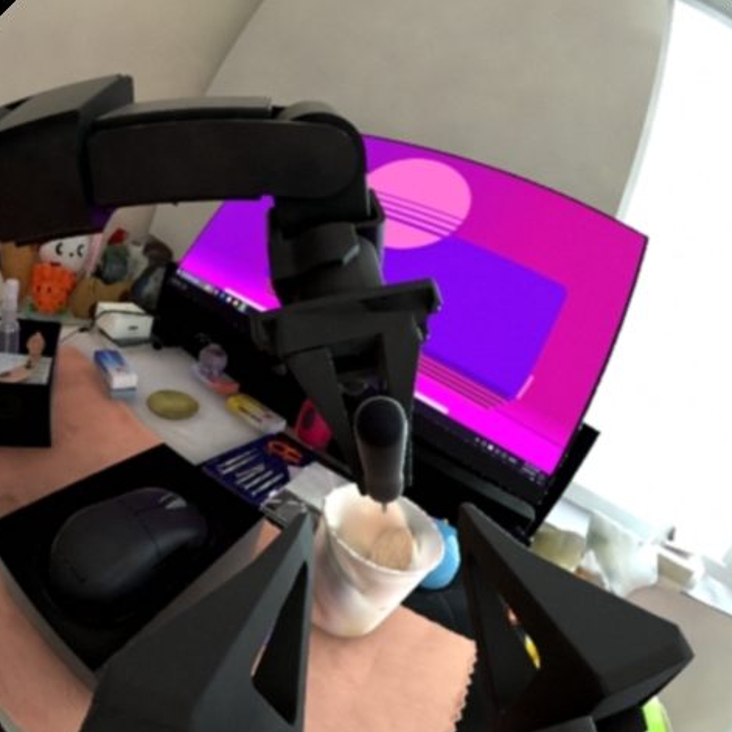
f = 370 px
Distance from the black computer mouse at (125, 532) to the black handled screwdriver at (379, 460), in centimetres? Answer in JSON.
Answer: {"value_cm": 15.9}
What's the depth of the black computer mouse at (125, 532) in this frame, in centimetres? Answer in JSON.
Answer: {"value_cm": 16.5}
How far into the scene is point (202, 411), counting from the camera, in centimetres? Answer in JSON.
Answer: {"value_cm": 47.2}
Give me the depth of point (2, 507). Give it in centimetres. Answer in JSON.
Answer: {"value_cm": 17.6}
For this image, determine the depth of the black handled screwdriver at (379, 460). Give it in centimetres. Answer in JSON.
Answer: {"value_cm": 14.1}
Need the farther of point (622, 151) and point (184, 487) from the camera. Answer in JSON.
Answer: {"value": "point (622, 151)"}
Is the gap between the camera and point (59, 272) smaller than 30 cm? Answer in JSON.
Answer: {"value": false}
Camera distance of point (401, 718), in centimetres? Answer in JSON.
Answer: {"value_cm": 16.9}
